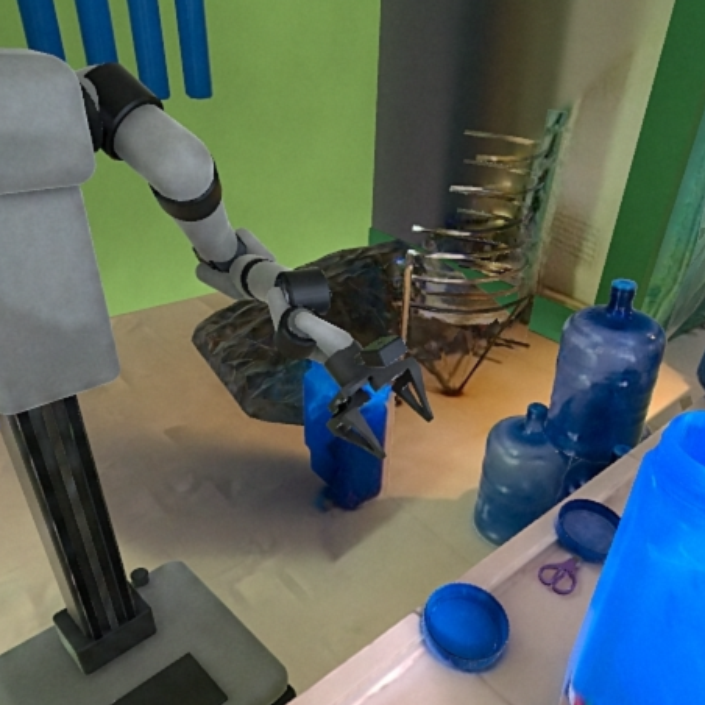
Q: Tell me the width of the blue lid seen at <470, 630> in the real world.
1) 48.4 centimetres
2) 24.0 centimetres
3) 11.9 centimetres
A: 3
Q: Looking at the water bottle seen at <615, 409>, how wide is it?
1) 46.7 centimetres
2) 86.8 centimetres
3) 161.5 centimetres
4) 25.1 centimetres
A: 4
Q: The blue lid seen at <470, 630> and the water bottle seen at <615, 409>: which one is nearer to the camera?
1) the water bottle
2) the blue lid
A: 2
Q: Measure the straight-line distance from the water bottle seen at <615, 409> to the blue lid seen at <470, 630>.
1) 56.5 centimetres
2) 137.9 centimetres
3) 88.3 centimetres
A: 3
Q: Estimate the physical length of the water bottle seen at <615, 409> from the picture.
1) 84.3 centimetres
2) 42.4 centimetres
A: 2
